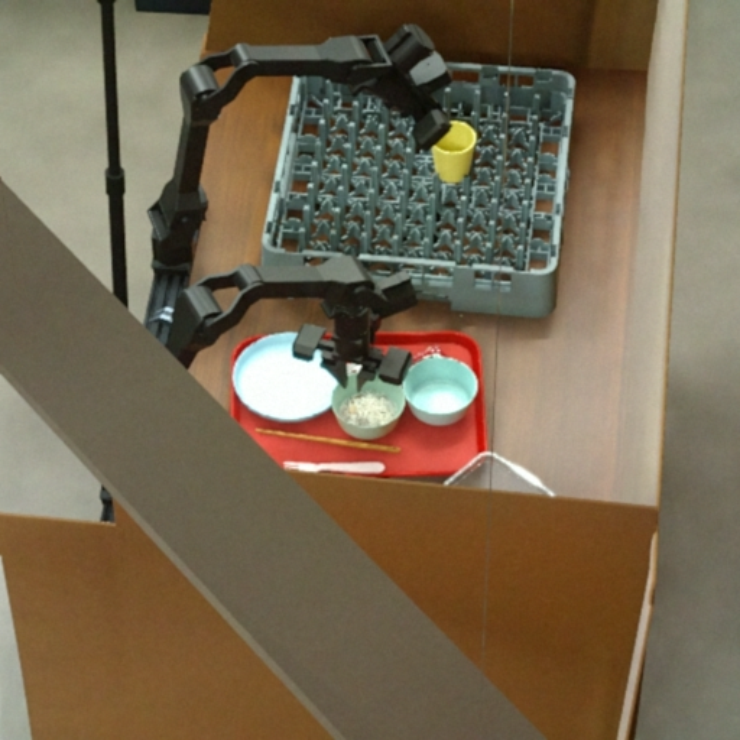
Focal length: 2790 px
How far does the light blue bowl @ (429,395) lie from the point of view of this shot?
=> The distance between the camera and the light blue bowl @ (429,395) comes out to 4.54 metres.
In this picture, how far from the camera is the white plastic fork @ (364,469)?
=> The image puts the white plastic fork @ (364,469) at a depth of 4.43 metres.
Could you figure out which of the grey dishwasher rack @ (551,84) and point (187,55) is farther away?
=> Given the grey dishwasher rack @ (551,84) and point (187,55), the farther one from the lens is point (187,55).
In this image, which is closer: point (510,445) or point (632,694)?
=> Weighing point (510,445) against point (632,694) for camera distance, the nearer is point (632,694).
